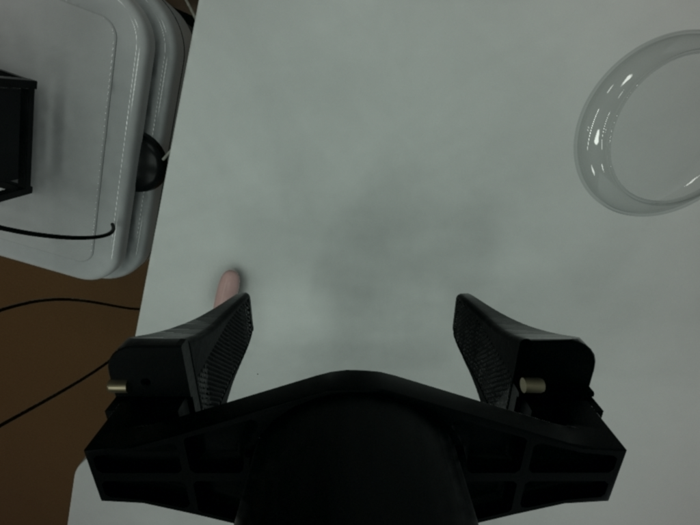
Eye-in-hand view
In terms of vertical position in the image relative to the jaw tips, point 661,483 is further down.
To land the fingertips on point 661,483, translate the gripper 25.1 cm to the right, 18.9 cm down and 5.6 cm forward.
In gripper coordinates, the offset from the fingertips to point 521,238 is 10.2 cm to the right, 2.1 cm up and 5.5 cm forward.
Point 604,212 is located 16.3 cm from the end effector's fingertips.
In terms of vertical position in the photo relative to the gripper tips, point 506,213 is further up.
